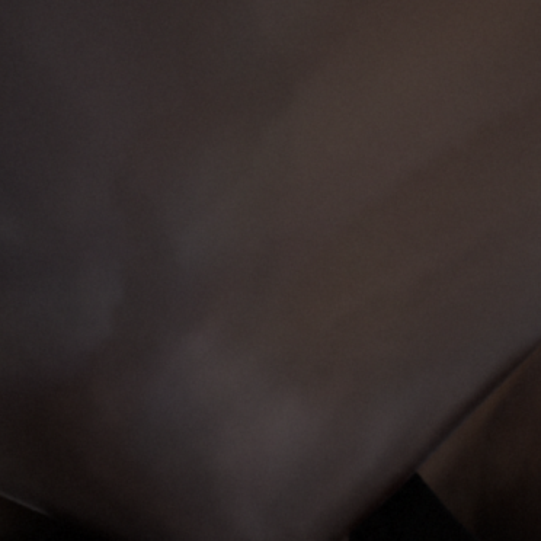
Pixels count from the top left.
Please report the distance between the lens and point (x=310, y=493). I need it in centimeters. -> The distance from the camera to point (x=310, y=493) is 7.2 centimetres.
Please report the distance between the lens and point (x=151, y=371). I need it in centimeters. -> The distance from the camera to point (x=151, y=371) is 6.1 centimetres.
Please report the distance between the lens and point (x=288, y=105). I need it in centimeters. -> The distance from the camera to point (x=288, y=105) is 4.6 centimetres.
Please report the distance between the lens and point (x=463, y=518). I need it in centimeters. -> The distance from the camera to point (x=463, y=518) is 10.5 centimetres.
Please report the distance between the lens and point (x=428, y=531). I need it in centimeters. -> The distance from the camera to point (x=428, y=531) is 7.8 centimetres.
